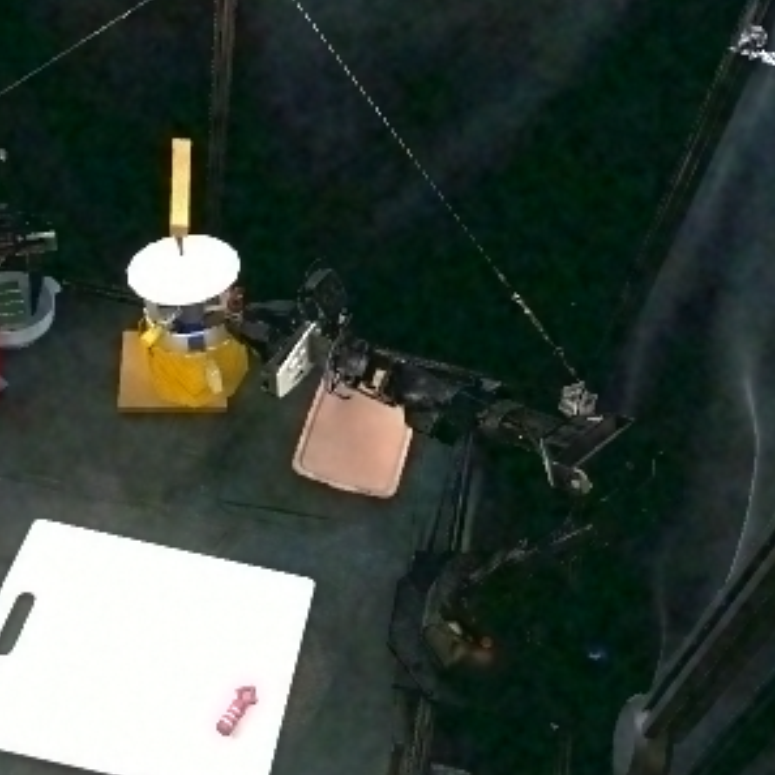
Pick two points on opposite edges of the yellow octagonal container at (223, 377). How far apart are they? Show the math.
Actual span ≈ 12.2 cm
Edge pixels: (151, 378), (247, 368)
Apparent span = √((247 - 151)² + (378 - 368)²) = 97 px
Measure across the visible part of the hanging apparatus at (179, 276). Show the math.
Actual span ≈ 12.6 cm
Edge pixels: (128, 273), (232, 281)
Apparent span = √((232 - 128)² + (281 - 273)²) = 104 px
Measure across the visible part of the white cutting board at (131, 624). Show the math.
Actual span ≈ 27.6 cm
Edge pixels: (99, 772), (150, 542)
Apparent span = √((150 - 99)² + (772 - 542)²) = 236 px
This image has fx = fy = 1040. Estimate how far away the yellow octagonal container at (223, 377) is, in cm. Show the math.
Distance from the camera = focal length × actual span / apparent span = 1040 × 12.2 / 97 = 130.8 cm
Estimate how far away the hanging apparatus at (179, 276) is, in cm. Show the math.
Distance from the camera = focal length × actual span / apparent span = 1040 × 12.6 / 104 = 126.0 cm
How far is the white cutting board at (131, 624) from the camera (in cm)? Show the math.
Distance from the camera = focal length × actual span / apparent span = 1040 × 27.6 / 236 = 121.6 cm
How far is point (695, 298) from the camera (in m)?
1.179
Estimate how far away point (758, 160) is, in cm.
105.7
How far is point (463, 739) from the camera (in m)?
1.220
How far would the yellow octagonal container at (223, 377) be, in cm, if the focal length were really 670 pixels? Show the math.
Distance from the camera = focal length × actual span / apparent span = 670 × 12.2 / 97 = 84.3 cm
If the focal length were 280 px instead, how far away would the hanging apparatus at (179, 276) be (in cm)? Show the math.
Distance from the camera = focal length × actual span / apparent span = 280 × 12.6 / 104 = 33.9 cm
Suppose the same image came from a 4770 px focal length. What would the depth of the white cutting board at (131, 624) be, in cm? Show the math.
Distance from the camera = focal length × actual span / apparent span = 4770 × 27.6 / 236 = 557.8 cm
